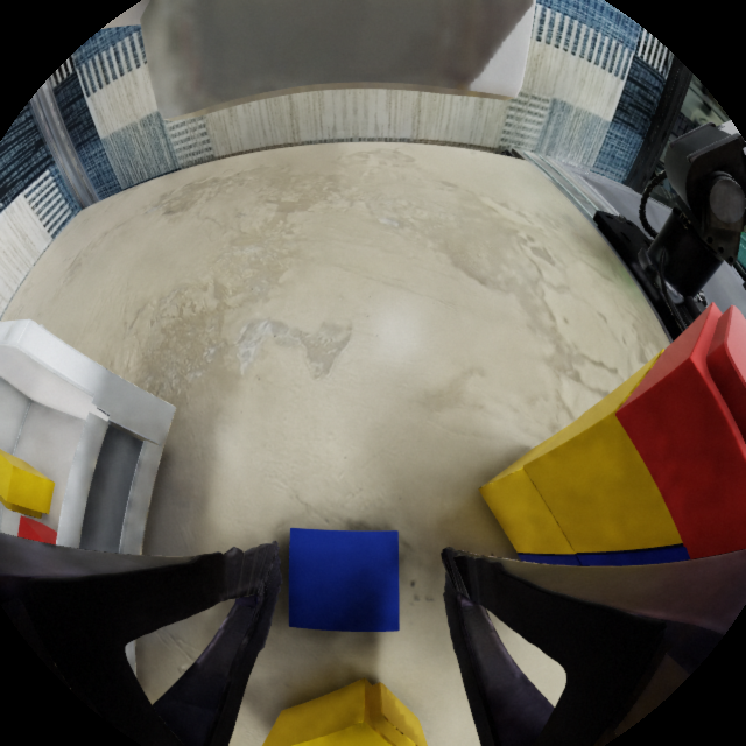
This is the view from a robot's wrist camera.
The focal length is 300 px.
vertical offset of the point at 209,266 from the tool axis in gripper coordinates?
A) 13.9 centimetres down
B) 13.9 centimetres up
B) 13.9 centimetres up
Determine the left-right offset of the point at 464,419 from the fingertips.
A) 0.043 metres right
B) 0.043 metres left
A) 0.043 metres right
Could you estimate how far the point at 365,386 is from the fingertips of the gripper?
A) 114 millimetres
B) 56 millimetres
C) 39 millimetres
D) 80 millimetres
D) 80 millimetres
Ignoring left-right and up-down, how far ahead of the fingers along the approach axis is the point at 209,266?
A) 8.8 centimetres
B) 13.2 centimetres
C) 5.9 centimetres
A) 8.8 centimetres
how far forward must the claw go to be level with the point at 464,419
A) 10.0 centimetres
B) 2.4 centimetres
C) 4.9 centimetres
C) 4.9 centimetres
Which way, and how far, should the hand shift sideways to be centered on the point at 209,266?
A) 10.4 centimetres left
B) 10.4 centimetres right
A) 10.4 centimetres left
